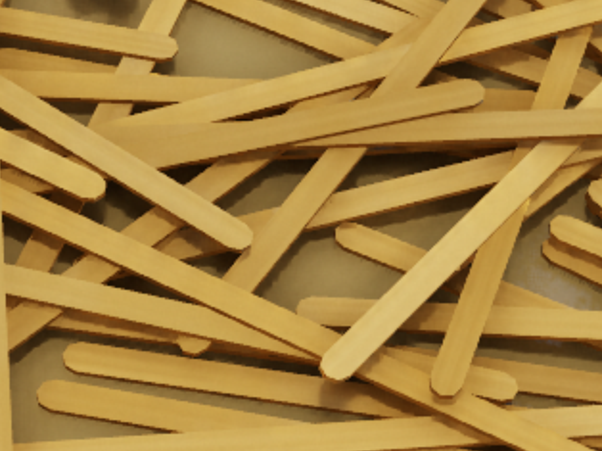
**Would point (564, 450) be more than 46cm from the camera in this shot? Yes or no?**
no

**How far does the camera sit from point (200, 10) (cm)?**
39.9cm

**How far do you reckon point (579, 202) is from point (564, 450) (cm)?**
5.6cm

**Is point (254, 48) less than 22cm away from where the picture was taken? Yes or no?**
no

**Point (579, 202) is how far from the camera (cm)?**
38.8cm

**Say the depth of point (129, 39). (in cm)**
38.7cm

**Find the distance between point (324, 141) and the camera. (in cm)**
37.6cm

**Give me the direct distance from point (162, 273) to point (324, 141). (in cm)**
4.0cm

